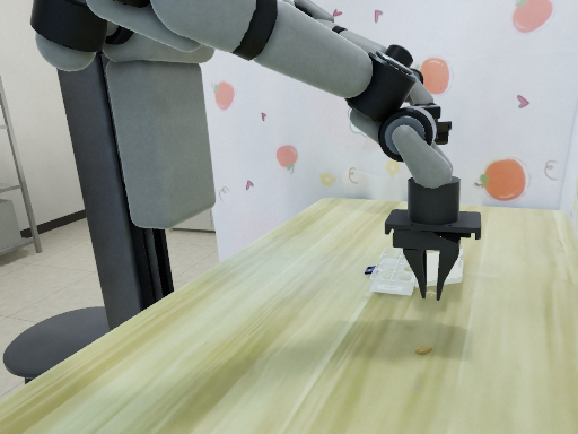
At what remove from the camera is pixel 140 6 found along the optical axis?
37.4 cm

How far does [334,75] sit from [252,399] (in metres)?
0.337

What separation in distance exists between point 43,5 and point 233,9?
354mm

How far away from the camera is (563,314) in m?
0.555

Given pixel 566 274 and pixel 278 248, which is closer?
pixel 566 274

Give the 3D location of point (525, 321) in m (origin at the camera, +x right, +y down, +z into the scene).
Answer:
(0.300, 0.132, 0.545)

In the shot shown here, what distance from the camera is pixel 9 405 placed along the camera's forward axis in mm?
454

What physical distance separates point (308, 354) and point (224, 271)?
0.298m

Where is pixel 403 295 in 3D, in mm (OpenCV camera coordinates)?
(169, 116, 634)

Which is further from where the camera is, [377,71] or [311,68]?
[377,71]

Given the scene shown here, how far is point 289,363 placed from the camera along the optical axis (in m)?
0.493

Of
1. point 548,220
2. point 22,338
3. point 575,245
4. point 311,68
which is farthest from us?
point 22,338

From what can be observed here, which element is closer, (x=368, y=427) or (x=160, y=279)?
(x=368, y=427)

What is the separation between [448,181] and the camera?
18.13 inches

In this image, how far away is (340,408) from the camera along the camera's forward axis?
418 millimetres

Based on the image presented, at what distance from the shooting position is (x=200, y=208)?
81.7 centimetres

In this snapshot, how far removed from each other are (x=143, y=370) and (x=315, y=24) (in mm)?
419

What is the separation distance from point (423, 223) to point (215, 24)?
294 mm

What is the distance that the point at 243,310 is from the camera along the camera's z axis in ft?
2.041

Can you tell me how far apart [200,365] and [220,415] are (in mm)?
91

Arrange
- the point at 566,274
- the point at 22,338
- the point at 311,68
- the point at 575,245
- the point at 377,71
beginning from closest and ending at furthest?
1. the point at 311,68
2. the point at 377,71
3. the point at 566,274
4. the point at 575,245
5. the point at 22,338

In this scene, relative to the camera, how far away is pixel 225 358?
0.509m

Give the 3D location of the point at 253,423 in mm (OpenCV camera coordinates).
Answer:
(-34, 195, 406)
